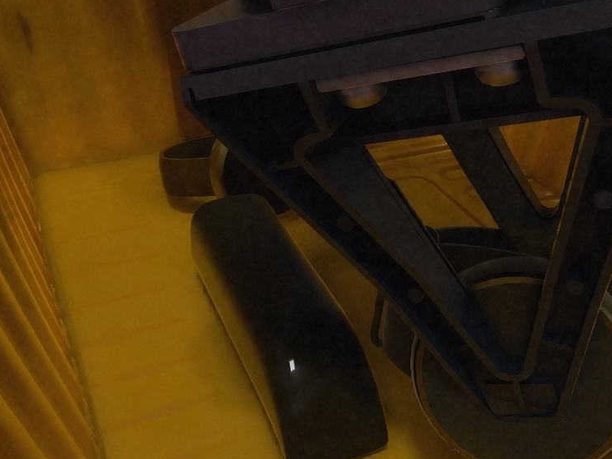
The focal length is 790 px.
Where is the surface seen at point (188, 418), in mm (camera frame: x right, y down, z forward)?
(-25, 41, 174)

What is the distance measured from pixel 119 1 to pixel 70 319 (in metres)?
0.109

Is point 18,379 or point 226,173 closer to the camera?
point 18,379

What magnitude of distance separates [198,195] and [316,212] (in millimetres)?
116

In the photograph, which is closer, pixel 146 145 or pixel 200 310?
pixel 200 310

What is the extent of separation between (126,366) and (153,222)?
0.200 ft

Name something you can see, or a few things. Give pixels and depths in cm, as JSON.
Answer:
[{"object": "black curved bar", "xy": [287, 368], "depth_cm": 15.8}]

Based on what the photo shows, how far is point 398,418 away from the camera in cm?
17.4

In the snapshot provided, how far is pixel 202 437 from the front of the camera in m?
0.170

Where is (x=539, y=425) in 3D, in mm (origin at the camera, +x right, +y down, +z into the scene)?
(41, 34, 138)

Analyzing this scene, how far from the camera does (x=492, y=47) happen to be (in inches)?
3.55

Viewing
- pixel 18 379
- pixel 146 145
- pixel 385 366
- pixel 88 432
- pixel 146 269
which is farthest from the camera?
pixel 146 145

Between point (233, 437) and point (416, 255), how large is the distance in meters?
0.067

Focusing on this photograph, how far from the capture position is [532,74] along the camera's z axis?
91mm

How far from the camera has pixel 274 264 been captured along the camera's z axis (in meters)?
0.179

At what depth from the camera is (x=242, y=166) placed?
229 mm

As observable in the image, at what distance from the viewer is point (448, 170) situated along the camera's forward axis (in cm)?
27.1

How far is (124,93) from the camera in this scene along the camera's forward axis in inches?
10.38
